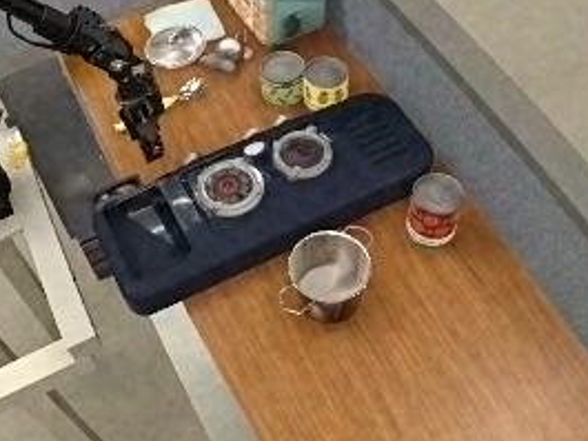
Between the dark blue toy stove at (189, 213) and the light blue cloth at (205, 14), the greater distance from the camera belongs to the light blue cloth.
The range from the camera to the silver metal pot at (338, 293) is 34.3 inches.
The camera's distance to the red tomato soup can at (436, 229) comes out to 34.1 inches.
